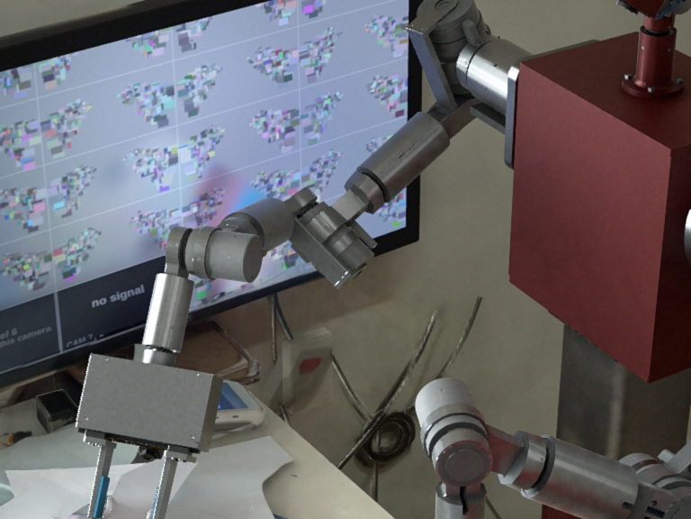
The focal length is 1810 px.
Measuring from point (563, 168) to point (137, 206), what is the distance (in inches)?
23.00

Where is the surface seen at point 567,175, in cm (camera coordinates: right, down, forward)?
(24.8, -9.4, 202.2)

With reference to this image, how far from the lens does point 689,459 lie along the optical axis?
5.588 ft

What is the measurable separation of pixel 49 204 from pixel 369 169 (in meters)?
0.398

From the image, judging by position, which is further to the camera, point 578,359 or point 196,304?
point 196,304

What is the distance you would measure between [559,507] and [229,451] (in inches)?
28.63

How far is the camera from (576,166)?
200.2 centimetres

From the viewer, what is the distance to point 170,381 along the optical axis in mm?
1979

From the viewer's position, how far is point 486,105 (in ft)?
7.360

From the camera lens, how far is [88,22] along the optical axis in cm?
216.5

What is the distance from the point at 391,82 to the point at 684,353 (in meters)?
0.667

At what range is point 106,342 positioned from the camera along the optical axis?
2.368 metres

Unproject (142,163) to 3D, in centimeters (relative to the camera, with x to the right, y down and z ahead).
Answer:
(-25.6, -12.1, 228.4)

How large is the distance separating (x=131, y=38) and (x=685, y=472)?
2.940 ft

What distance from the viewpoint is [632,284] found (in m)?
1.971

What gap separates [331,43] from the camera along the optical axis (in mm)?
2389

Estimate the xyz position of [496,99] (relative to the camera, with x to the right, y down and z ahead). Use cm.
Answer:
(18.2, -19.3, 218.7)

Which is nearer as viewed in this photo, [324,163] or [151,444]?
[151,444]

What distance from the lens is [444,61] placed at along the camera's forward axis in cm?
226.7

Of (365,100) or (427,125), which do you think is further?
(365,100)

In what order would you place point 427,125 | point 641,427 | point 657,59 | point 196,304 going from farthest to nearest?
point 196,304 > point 427,125 > point 641,427 > point 657,59

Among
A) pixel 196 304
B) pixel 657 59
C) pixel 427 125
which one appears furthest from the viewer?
pixel 196 304

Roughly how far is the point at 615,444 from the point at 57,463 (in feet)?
2.238
